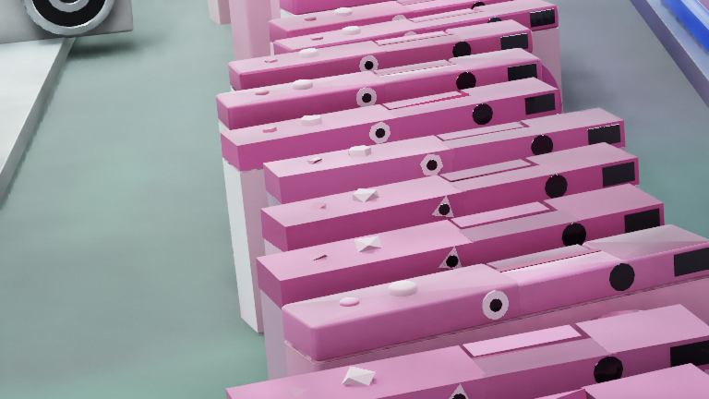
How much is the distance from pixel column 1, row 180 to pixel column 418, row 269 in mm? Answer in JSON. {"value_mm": 349}
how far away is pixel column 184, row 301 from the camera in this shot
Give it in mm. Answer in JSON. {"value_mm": 744}
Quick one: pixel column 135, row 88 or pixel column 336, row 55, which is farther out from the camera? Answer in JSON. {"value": "pixel column 135, row 88"}
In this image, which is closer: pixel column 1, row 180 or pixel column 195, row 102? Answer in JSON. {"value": "pixel column 1, row 180"}
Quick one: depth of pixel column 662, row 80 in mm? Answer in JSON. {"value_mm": 1000}
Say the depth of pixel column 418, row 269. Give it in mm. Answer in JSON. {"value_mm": 575}
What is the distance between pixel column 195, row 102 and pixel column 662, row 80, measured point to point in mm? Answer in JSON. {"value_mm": 224}
